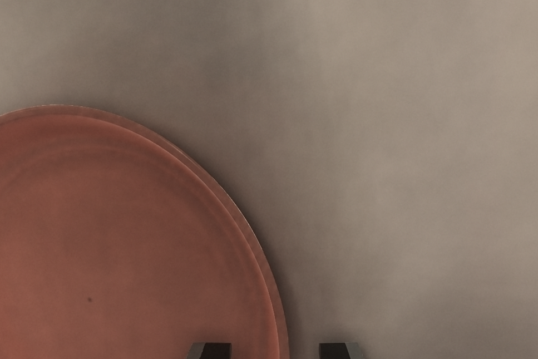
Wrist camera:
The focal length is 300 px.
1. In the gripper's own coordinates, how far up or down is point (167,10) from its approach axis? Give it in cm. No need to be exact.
up 14
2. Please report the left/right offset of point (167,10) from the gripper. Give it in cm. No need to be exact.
left 5
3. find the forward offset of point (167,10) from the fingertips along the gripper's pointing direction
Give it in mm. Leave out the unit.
31
